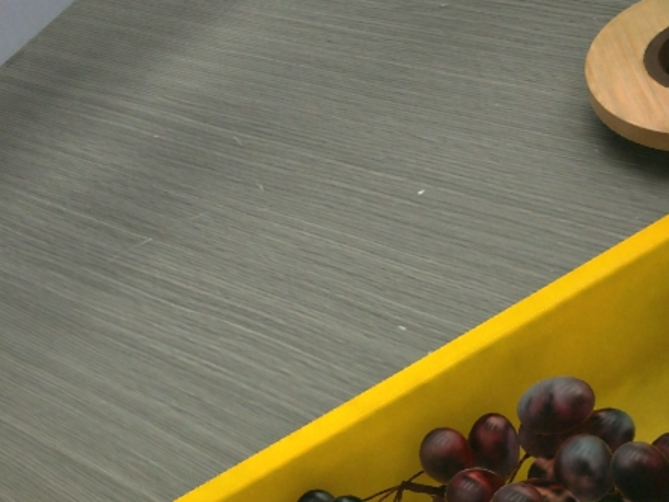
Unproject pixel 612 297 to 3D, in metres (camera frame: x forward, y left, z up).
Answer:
(0.454, -0.110, -0.018)

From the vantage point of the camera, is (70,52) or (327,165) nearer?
(327,165)

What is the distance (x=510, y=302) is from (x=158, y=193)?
23.3 cm

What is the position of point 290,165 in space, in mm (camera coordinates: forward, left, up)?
(649, 25, 49)

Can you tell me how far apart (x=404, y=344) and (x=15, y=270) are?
0.250 m

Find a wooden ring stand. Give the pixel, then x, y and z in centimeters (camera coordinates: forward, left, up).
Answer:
(635,44), at (59.2, -15.5, 10.7)

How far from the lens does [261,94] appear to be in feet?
2.308

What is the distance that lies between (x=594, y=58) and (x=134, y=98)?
303 mm

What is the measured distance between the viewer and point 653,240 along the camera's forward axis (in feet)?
1.481

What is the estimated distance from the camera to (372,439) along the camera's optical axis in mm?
440

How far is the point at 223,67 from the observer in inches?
28.97

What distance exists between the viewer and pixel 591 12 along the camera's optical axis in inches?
26.22

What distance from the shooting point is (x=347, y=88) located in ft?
2.241

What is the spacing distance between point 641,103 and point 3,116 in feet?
1.415

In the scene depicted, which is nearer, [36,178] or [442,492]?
[442,492]

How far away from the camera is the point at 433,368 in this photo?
438 mm

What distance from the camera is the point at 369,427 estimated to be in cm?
43.6

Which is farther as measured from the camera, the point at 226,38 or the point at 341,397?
the point at 226,38
